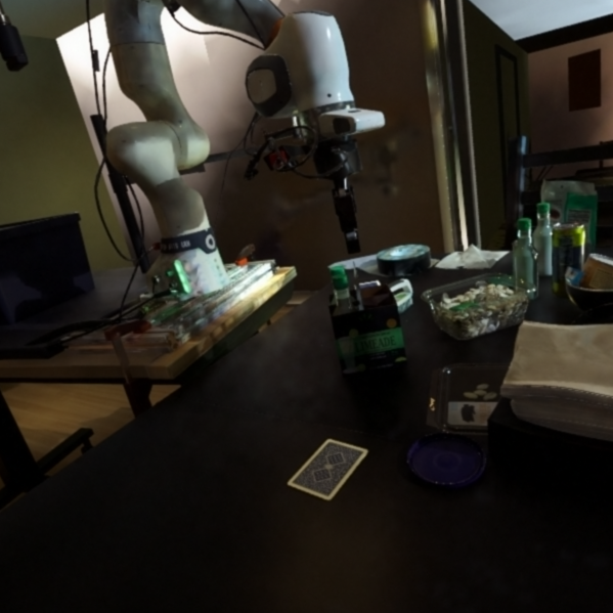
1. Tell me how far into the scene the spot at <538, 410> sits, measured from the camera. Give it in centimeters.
Looking through the camera, the spot at <538, 410> is about 46.2 centimetres away.
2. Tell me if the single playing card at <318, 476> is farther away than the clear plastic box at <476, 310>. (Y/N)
N
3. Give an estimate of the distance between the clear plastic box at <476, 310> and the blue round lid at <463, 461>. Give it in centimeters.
The Euclidean distance from the clear plastic box at <476, 310> to the blue round lid at <463, 461> measures 31.6 centimetres.
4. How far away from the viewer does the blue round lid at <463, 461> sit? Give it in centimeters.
The estimated depth of the blue round lid at <463, 461> from the camera is 49.0 centimetres.
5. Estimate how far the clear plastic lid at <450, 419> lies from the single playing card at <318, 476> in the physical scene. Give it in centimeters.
The distance from the single playing card at <318, 476> to the clear plastic lid at <450, 419> is 18.6 centimetres.
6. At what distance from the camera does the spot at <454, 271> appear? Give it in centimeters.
The spot at <454, 271> appears at a camera distance of 113.1 centimetres.
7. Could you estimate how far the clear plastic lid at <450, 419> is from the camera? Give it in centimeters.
The estimated depth of the clear plastic lid at <450, 419> from the camera is 55.8 centimetres.
